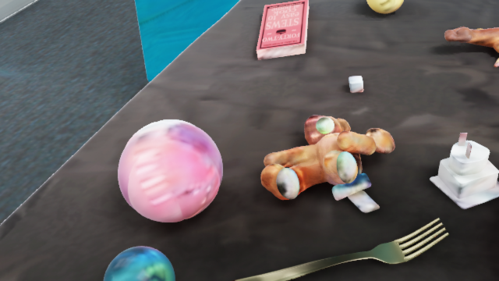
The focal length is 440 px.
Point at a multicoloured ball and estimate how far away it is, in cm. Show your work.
Position in the image: (172, 160)
Opposite edges: (132, 208), (206, 134)
Size in the image = √((206 - 132)² + (208 - 134)²) = 105 px
Physical size ≈ 10.5 cm
Distance from the camera = focal length · physical size / size in the image = 440 · 10.5 / 105 = 44.0 cm
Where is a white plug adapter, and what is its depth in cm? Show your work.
Position in the image: (469, 180)
Opposite edges: (452, 200), (489, 151)
Size in the image = √((489 - 452)² + (200 - 151)²) = 61 px
Physical size ≈ 6.0 cm
Distance from the camera = focal length · physical size / size in the image = 440 · 6.0 / 61 = 43.3 cm
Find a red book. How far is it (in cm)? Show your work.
Position in the image: (282, 38)
Opposite edges: (260, 30), (307, 30)
Size in the image = 307 - 260 = 47 px
Physical size ≈ 8.1 cm
Distance from the camera = focal length · physical size / size in the image = 440 · 8.1 / 47 = 75.8 cm
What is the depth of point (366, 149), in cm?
45.7
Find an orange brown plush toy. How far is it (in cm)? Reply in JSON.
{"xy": [341, 166], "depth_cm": 43.4}
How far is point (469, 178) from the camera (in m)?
0.43
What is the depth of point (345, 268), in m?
0.41
